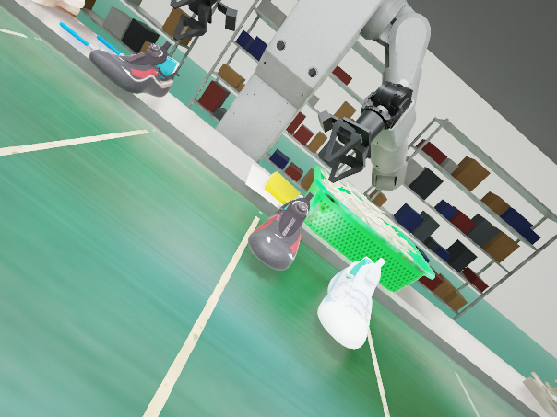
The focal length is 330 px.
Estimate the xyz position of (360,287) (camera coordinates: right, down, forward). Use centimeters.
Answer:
(14.7, 14.3, 59.8)

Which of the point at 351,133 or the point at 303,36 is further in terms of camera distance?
the point at 303,36

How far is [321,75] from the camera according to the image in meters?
0.979

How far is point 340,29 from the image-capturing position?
938 mm

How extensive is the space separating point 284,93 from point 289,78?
2.17 inches

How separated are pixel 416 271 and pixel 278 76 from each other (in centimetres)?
68.3

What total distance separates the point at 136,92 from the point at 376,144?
601mm

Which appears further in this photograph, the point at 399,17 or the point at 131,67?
the point at 399,17

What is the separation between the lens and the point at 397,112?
722 mm

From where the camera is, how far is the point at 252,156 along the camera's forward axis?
1134mm

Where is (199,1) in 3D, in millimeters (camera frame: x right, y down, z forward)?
(-187, -493, 795)

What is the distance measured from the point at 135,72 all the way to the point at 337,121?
17.91 inches

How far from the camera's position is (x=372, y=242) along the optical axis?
83.2 centimetres

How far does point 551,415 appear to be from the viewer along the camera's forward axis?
97.3 cm

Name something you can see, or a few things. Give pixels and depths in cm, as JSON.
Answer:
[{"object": "white sheet", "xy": [257, 179], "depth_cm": 89.3}, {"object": "shoe sole", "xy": [51, 3], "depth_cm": 87.7}]

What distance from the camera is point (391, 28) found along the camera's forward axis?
3.306ft

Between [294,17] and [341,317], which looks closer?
[341,317]

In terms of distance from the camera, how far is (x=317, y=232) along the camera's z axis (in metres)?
0.851
